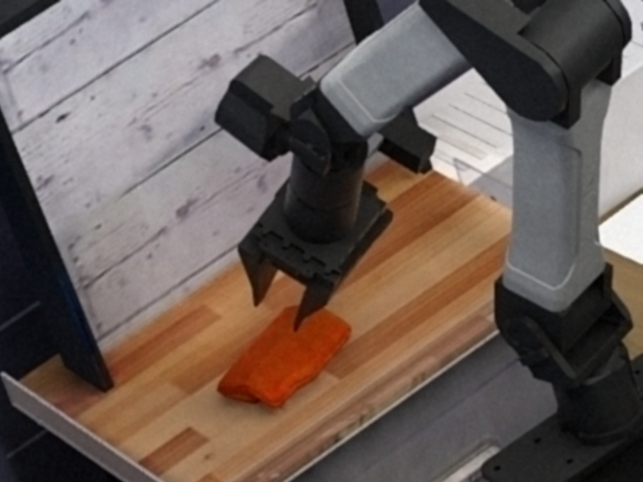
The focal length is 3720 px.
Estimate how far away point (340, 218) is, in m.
2.907
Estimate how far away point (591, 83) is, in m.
2.637
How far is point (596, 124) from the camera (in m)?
2.649
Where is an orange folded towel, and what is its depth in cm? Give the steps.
Position in the image: (277, 368)
Edges: (244, 402), (330, 310)
Apparent span = √((330 - 244)² + (402 - 310)²) = 126 px
True span ≈ 10.8 cm
Distance = focal length · true span / apparent span = 3720 · 10.8 / 126 = 318.9 cm
